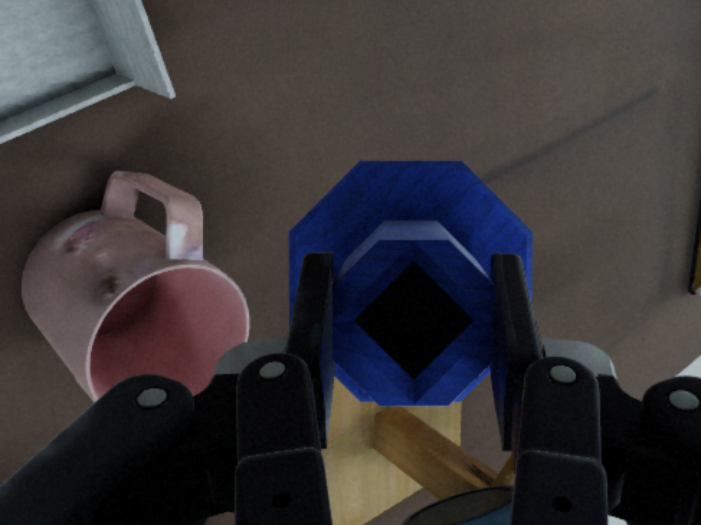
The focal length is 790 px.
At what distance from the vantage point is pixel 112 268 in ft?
1.191

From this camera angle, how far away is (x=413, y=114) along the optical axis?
1.798 ft

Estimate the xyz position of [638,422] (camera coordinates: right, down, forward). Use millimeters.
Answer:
(46, 25, 125)

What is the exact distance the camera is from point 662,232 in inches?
32.69

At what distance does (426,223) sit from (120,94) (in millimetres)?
271

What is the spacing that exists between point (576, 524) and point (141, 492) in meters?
0.067

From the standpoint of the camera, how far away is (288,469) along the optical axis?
107mm

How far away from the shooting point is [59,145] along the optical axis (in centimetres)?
40.7

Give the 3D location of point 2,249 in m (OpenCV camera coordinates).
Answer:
(-0.174, -0.007, 0.408)

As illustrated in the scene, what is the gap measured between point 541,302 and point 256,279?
314 mm

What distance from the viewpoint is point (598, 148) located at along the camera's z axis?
2.286ft

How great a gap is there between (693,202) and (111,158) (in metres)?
0.667

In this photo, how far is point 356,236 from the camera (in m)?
0.210

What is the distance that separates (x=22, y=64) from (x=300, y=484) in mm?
334

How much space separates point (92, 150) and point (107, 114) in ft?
0.067

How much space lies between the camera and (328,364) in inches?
6.05

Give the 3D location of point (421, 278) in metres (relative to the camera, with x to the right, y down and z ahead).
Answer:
(0.017, 0.004, 0.186)

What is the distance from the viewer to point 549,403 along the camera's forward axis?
12.1 cm
